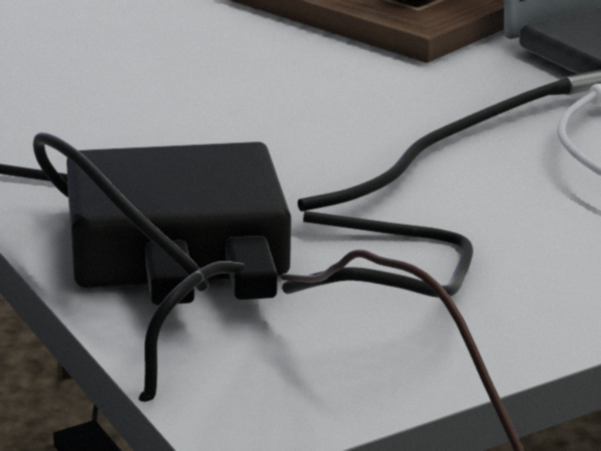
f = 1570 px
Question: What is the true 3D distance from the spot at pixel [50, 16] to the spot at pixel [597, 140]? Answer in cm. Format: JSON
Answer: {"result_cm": 28.3}

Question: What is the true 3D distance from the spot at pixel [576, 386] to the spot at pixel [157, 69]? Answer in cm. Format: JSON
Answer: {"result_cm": 29.2}

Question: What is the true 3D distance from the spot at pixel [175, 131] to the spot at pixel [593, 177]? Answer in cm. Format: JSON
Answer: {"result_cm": 17.2}

